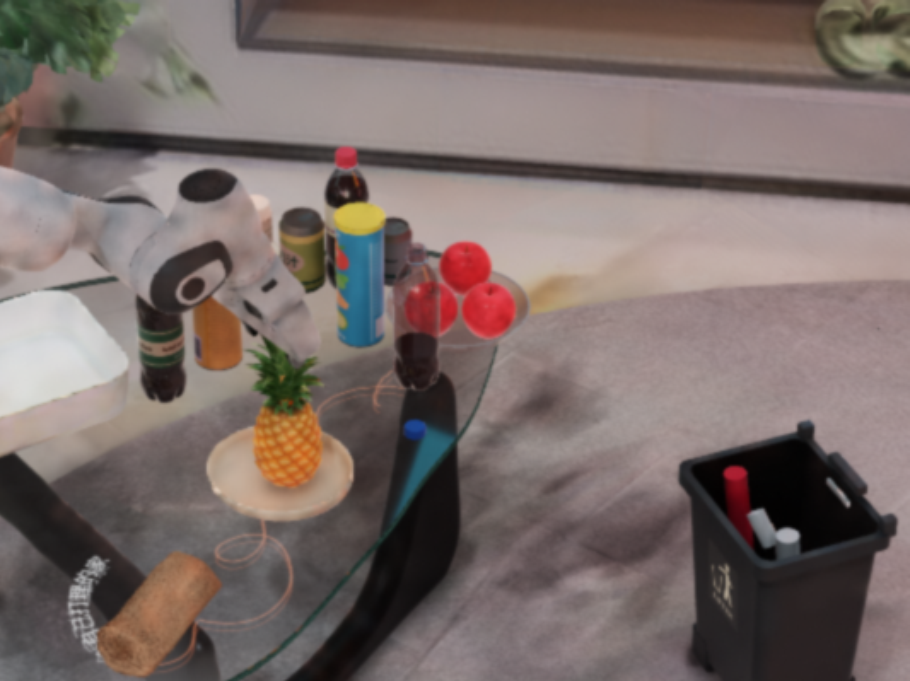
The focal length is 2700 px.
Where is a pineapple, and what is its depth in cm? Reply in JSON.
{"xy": [280, 459], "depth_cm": 351.3}
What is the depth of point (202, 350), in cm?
377.4
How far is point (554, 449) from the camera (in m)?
4.284
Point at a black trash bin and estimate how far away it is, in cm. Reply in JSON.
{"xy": [764, 584], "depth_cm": 355.7}
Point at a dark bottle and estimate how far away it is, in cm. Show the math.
Position in the image: (152, 355)
Endpoints: (138, 349), (184, 346)
Size in the image = sqrt((184 - 138)^2 + (349 - 346)^2) = 46 px
Physical size ≈ 6.3 cm
Distance from the camera = focal length * physical size / size in the image = 2700 * 6.3 / 46 = 369.8 cm
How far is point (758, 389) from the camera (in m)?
4.416
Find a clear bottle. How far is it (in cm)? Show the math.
Position in the image: (424, 308)
Endpoints: (393, 316), (440, 316)
Size in the image = 440 - 393 = 47 px
Physical size ≈ 6.4 cm
Distance from the camera = focal length * physical size / size in the image = 2700 * 6.4 / 47 = 367.7 cm
